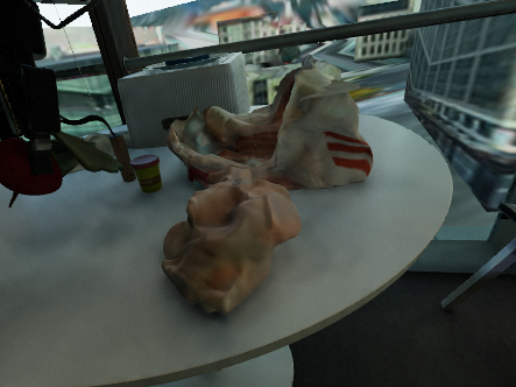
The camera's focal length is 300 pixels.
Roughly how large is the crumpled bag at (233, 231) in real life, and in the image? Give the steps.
True span ≈ 15.5 cm
Edges: (184, 298), (269, 182)
Span in the image = √((269 − 184)² + (298 − 182)²) = 144 px
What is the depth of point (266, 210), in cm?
27.8
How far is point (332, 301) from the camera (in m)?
0.28
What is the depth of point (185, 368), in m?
0.24
